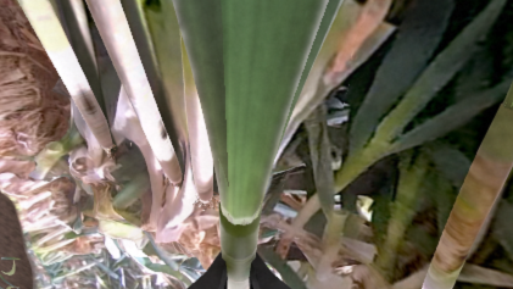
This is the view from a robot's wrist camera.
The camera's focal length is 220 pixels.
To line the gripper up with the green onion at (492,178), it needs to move 17 centimetres right.
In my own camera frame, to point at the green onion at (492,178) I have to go up.
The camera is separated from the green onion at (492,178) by 15 centimetres.
